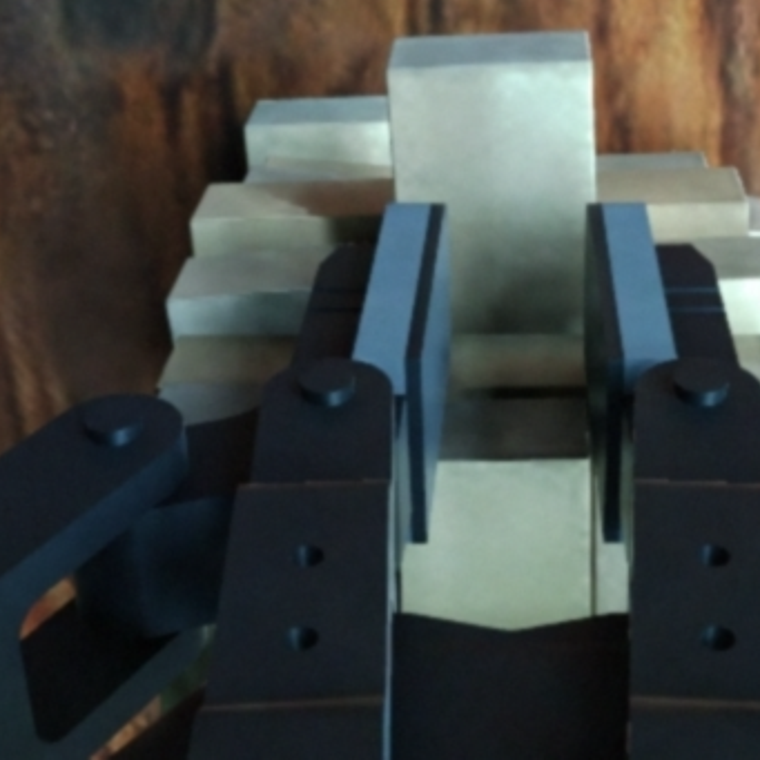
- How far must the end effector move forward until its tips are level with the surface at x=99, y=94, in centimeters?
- 8.9 cm
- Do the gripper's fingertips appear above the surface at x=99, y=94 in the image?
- no
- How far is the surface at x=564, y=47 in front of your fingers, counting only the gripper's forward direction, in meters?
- 0.024 m
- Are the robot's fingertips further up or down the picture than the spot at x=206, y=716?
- up
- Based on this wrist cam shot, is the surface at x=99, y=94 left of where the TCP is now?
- yes
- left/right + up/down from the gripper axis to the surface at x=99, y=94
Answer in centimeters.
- left: 7.0 cm; down: 1.1 cm
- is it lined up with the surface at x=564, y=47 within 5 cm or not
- yes
